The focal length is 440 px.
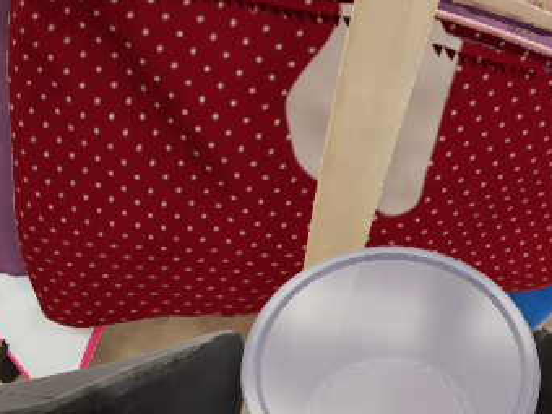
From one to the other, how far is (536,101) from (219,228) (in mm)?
214

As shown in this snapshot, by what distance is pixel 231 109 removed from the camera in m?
0.238

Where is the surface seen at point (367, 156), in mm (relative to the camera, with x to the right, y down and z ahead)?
(31, -18, 150)

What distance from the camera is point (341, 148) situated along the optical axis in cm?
14.9

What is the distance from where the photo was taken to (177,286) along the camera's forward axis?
313 mm

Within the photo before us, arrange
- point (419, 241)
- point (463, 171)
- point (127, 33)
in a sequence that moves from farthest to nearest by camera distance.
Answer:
point (419, 241)
point (463, 171)
point (127, 33)

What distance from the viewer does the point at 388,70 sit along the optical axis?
5.05 inches

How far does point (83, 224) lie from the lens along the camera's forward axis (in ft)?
0.907

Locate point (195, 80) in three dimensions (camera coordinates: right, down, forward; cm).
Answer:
(-4.4, -6.7, 22.8)

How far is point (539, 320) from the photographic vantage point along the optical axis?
0.444 m

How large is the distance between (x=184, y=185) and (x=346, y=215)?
0.441 ft

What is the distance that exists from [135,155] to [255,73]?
86 mm

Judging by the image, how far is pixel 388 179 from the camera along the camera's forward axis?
0.912 feet

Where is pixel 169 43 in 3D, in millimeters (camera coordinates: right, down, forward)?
(-57, -84, 215)

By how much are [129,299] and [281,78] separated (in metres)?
0.193

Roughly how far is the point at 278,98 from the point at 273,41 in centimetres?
3.4

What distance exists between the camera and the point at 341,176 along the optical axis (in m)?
0.157

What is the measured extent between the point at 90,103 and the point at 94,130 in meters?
0.017

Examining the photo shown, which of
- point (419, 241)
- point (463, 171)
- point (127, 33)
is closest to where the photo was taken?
point (127, 33)

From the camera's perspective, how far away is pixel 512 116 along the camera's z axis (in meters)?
0.236

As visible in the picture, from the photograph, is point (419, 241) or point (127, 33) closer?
point (127, 33)
